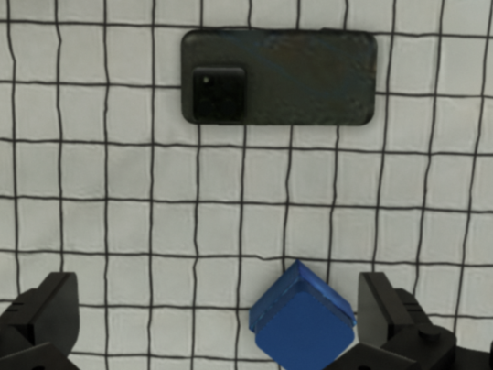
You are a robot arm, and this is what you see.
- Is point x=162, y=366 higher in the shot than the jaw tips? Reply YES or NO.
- NO
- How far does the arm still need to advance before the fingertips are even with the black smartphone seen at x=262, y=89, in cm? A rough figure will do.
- Approx. 30 cm
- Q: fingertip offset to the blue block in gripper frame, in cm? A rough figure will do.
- Right 5 cm, down 13 cm, forward 25 cm
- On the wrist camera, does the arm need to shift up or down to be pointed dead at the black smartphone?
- Up
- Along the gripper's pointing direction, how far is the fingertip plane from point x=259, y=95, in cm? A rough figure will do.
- Approx. 30 cm
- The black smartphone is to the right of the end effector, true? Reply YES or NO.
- YES
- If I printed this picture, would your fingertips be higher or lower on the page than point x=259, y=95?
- Lower
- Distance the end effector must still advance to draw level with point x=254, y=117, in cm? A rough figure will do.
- Approx. 30 cm
